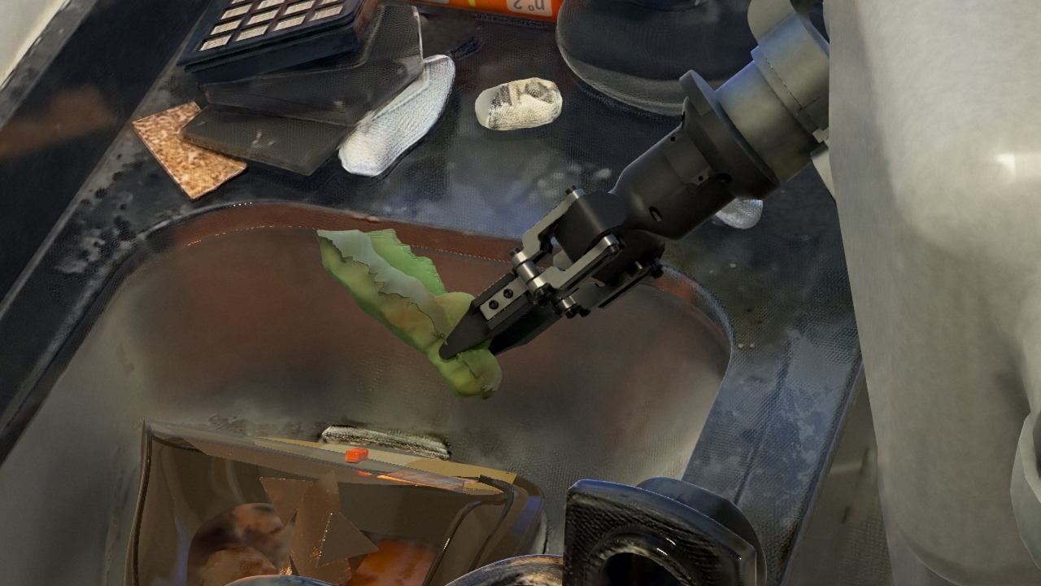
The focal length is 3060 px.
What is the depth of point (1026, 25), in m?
1.128
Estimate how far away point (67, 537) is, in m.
1.838
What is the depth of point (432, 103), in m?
1.923
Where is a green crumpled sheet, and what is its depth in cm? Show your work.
Location: (383, 295)
Edges: (342, 231), (500, 382)
Apparent size = √((500 - 342)² + (382 - 231)²) = 219 px
True size ≈ 12.1 cm
Distance from the camera = focal length × true size / apparent size = 3060 × 12.1 / 219 = 169.1 cm
